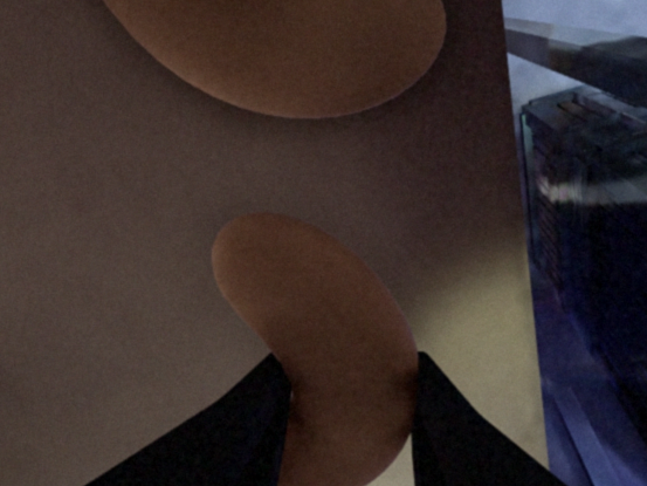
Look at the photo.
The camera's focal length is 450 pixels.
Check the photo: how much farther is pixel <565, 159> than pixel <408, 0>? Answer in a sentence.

Pixel <565, 159> sits deeper in the scene than pixel <408, 0>, by 58.4 cm.

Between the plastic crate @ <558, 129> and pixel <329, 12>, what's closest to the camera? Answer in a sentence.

Of the plastic crate @ <558, 129> and pixel <329, 12>, the camera is closer to pixel <329, 12>.

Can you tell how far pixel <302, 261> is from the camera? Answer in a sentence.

From where the picture was taken, pixel <302, 261> is about 8.7 cm away.

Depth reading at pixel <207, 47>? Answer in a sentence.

The distance between the camera and pixel <207, 47> comes out to 9.4 cm.

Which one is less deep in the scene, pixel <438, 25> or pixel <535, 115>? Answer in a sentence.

Between pixel <438, 25> and pixel <535, 115>, the one more in the foreground is pixel <438, 25>.

